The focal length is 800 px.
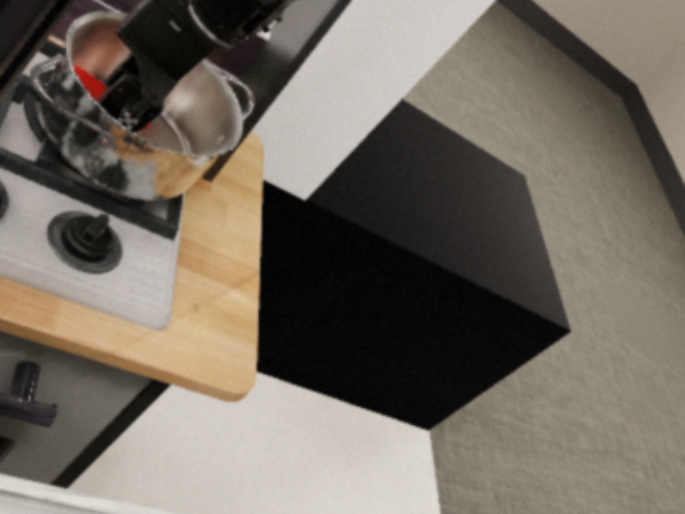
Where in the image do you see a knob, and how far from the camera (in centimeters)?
(87, 234), 53.2 centimeters

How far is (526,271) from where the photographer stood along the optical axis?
1.37 m

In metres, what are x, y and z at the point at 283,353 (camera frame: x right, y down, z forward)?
(-0.097, 0.159, 1.344)

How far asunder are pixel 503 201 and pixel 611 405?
95.0cm

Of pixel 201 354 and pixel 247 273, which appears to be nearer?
pixel 201 354

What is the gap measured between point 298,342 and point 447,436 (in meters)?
0.49

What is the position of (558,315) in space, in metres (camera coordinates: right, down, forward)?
(0.369, 0.100, 1.349)

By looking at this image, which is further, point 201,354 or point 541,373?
point 541,373

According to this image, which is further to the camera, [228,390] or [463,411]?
[463,411]

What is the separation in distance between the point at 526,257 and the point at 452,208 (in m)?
0.17

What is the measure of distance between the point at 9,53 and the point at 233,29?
31.3cm

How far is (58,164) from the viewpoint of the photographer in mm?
580

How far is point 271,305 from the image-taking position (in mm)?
1251

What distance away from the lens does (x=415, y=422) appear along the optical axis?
5.035 feet

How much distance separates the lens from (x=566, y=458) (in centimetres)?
186.8

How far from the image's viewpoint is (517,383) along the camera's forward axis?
6.318 ft

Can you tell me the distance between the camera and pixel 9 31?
0.688ft

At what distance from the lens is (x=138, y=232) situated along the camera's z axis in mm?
587
